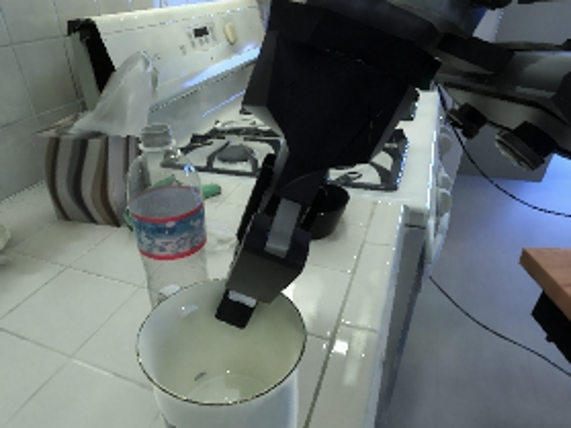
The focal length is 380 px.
Estimate the distance between the camera and the burner grate seen at (x=393, y=179). Answer in inches. 26.9 in
Which has the larger depth value, the oven door seen at (x=418, y=287) or the white mug seen at (x=220, y=383)? The oven door
which is nearer, the spot at pixel (x=220, y=68) or the pulled tissue seen at (x=129, y=78) The pulled tissue seen at (x=129, y=78)
Of the two, the clear plastic water bottle seen at (x=158, y=199) and the spot at pixel (x=285, y=199), which is closest to the camera? The spot at pixel (x=285, y=199)
Need to know how much deeper the spot at pixel (x=404, y=361) is than the spot at pixel (x=82, y=209). Answer in inches. 37.8 in
The spot at pixel (x=389, y=195) and the spot at pixel (x=281, y=308): which is further from the camera? The spot at pixel (x=389, y=195)
From where this photo was taken, how far away is the spot at pixel (x=281, y=107)? Answer in inches. 6.5 in
